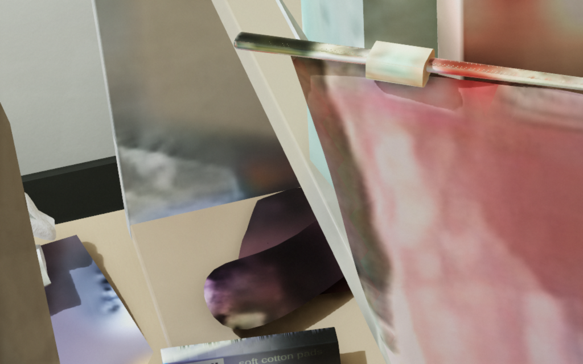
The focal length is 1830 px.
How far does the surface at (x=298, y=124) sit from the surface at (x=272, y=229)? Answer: 0.7 m
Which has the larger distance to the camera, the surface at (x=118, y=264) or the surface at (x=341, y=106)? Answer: The surface at (x=118, y=264)
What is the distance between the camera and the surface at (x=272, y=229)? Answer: 1.4 m
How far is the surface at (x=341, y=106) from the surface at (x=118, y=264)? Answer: 1.0 m
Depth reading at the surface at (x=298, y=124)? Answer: 0.7 m
